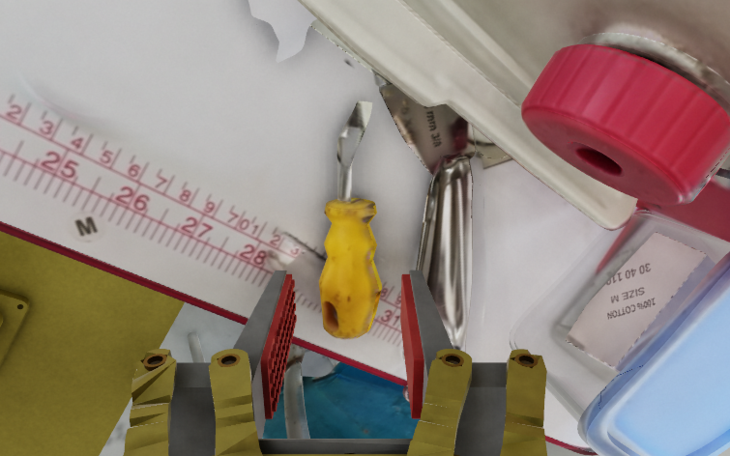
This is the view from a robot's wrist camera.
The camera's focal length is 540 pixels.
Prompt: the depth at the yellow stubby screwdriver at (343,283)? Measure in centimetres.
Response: 21.7 centimetres or so.

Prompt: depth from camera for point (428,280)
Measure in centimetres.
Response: That's 23.9 centimetres.

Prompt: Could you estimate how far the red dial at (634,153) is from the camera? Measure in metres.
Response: Maybe 0.108 metres.

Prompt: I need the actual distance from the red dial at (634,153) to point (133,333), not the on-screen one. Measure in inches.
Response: Looks like 27.7 inches.

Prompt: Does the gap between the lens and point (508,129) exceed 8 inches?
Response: no

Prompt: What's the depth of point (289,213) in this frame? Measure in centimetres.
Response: Close to 22.2 centimetres.

